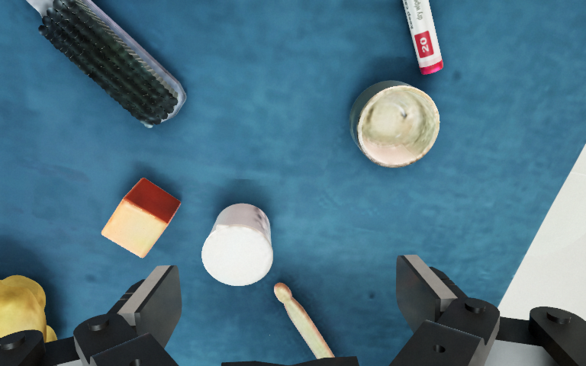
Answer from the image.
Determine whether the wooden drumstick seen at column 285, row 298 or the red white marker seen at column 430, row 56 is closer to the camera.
the red white marker

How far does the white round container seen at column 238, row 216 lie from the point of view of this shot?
28.9 cm

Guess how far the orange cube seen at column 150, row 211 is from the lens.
27.3 cm

